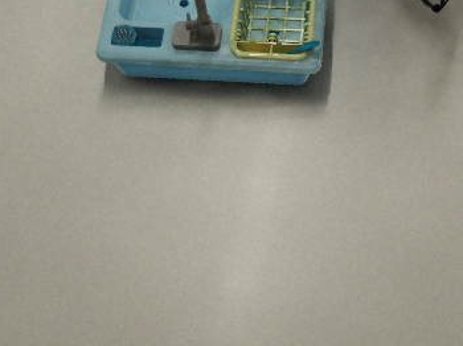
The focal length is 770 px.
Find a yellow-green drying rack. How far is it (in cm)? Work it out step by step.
Position in the image: (258, 48)
Edge pixels: (232, 12), (315, 18)
Size in the image = √((315 − 232)² + (18 − 12)²) = 83 px
True size ≈ 14.3 cm
Depth = focal length × true size / size in the image = 770 × 14.3 / 83 = 132.7 cm
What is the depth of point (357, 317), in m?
1.146
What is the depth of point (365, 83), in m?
1.349
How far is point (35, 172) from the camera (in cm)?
132.6
